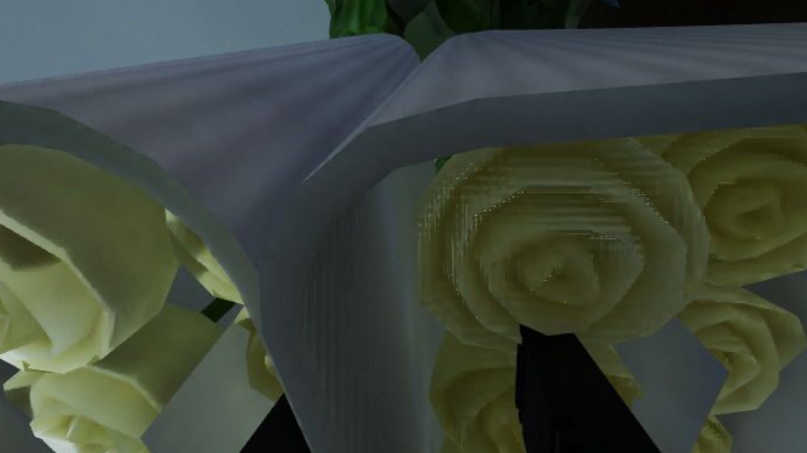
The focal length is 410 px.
[request] Quick one: in the hand's frame, is the spot at pixel (768, 426) up or down from the tool line, and how far? (Unit: centimeters) Answer in JSON. Count up as positive.
[reply] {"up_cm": -3.0}
[request] How far forward of the tool tip is the spot at pixel (768, 426), along the tool axis? (Unit: centimeters) Answer in JSON.
[reply] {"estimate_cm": 2.2}
[request] How much do the fingers need to go left or right to get in line with the spot at pixel (768, 426)? (Unit: centimeters) Answer in JSON. Use signs: + is right.
[reply] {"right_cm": 7.7}
